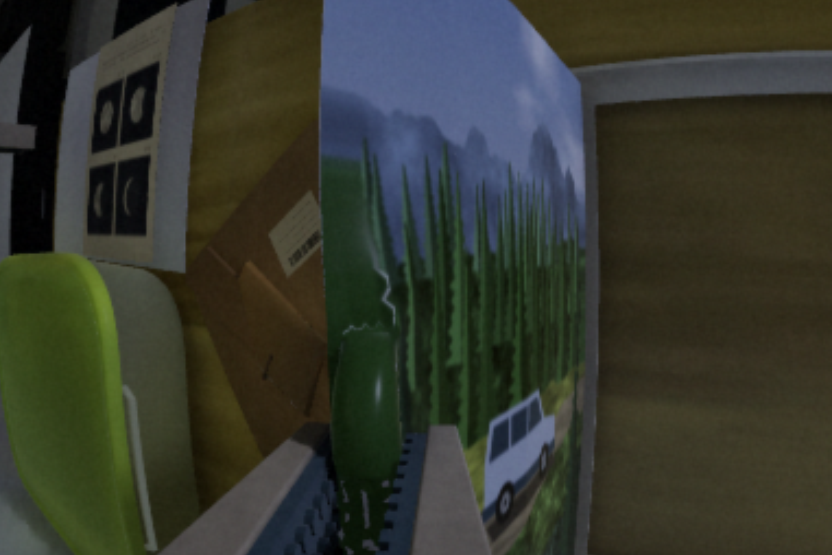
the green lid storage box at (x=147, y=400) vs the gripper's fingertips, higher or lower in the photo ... Higher.
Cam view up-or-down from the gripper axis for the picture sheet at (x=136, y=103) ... Up.
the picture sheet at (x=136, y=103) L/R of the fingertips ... Left.
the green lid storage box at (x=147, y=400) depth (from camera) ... 33 centimeters.
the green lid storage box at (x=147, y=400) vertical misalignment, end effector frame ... Down by 6 centimeters.
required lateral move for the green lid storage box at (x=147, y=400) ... Left.
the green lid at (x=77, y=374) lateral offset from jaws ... Left by 26 centimeters.
